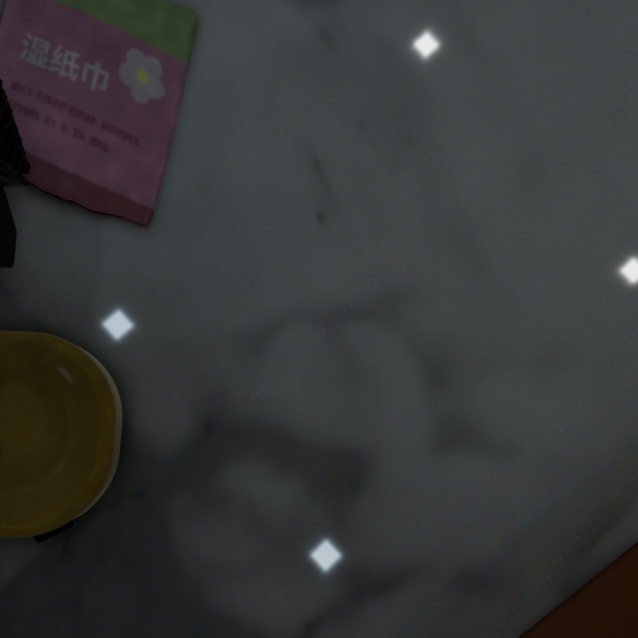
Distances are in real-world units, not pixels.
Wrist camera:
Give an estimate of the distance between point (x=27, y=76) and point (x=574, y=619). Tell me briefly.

Looks like 21.4 cm.

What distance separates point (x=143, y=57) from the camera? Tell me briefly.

Depth: 21.8 cm.

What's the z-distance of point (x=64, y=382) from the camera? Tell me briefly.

18.6 cm, roughly.

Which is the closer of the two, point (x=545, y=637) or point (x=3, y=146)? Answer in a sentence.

I'd say point (x=3, y=146).

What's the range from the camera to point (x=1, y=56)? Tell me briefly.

Close to 21.3 cm.

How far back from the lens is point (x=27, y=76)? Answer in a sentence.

Its depth is about 21.2 cm.

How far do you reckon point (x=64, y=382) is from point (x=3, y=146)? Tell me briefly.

6.0 cm

